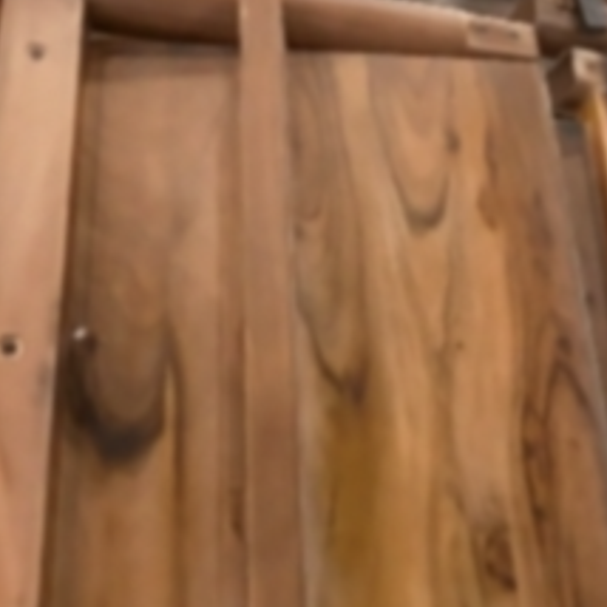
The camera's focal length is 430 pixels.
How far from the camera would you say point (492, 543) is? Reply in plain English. Measured from the camera, point (492, 543) is 0.194 m away.
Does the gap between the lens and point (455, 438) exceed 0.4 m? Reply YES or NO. NO
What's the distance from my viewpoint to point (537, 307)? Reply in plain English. The range from the camera to point (537, 307) is 0.237 m.
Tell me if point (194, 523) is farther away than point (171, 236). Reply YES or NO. NO
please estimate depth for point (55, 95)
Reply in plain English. In this image, the depth of point (55, 95) is roughly 0.230 m.
